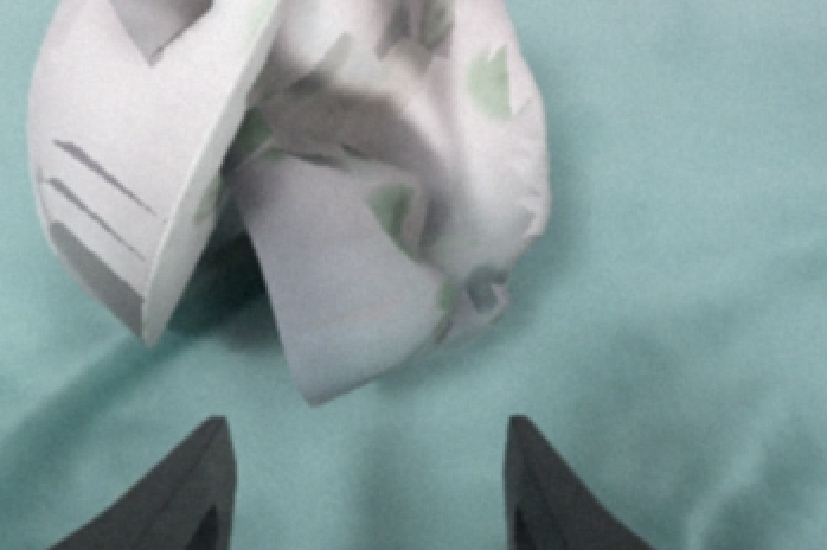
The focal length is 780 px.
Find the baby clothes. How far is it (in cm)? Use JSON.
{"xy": [396, 81], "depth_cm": 15.6}
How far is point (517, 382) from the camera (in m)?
0.22
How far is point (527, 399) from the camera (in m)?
0.21
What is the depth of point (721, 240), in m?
0.24
